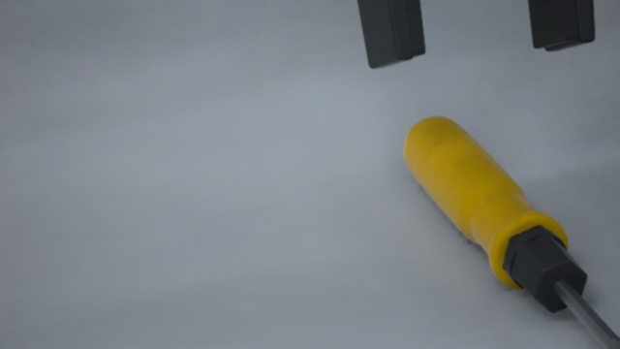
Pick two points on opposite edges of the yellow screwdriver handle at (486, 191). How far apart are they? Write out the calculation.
Real size ≈ 1.8 cm
Edge pixels: (453, 222), (507, 173)
Apparent size = sqrt((507 - 453)^2 + (222 - 173)^2) = 73 px
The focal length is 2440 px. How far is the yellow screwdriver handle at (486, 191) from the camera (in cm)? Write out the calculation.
Distance from the camera = focal length * real size / apparent size = 2440 * 1.8 / 73 = 60.2 cm
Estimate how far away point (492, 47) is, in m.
0.711
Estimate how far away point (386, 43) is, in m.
0.572
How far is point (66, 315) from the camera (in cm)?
56.7
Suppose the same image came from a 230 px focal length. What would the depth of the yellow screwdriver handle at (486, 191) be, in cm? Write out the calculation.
Distance from the camera = focal length * real size / apparent size = 230 * 1.8 / 73 = 5.7 cm
